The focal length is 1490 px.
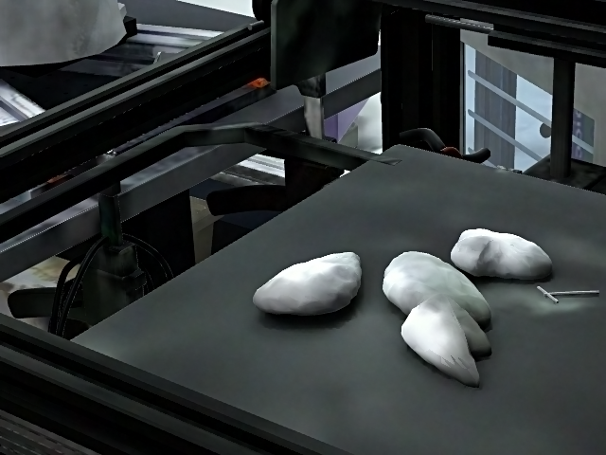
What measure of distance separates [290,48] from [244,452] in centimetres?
33.8

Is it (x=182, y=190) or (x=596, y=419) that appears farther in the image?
(x=182, y=190)

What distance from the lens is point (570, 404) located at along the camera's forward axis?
0.503 m

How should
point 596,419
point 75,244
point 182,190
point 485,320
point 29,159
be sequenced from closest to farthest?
point 596,419, point 485,320, point 29,159, point 75,244, point 182,190

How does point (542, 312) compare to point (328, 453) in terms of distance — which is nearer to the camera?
point (328, 453)

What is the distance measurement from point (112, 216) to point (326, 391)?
701 mm

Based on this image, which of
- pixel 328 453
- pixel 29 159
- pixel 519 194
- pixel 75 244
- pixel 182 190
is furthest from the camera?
pixel 182 190

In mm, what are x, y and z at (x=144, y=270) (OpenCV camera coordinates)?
(-135, 37, 1272)

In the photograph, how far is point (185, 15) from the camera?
1.636 meters

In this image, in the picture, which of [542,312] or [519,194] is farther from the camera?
[519,194]

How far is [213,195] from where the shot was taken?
58.26 inches

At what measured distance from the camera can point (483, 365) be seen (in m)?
0.528

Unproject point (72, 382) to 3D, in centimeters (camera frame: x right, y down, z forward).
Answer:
(-6.7, 4.5, 43.4)

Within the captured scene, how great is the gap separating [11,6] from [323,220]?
721 millimetres

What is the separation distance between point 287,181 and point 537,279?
2.751 ft

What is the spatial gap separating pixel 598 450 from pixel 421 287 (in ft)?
0.337

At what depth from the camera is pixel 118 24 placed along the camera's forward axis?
135.0 cm

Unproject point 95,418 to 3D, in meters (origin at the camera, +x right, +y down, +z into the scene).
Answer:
(-0.061, 0.056, 0.438)

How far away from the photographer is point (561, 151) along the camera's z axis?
0.753 m

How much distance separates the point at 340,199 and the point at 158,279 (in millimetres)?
725

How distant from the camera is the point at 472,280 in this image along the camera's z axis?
58.5 centimetres

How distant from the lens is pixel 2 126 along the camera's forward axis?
1220mm

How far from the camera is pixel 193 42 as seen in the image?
1.384 m
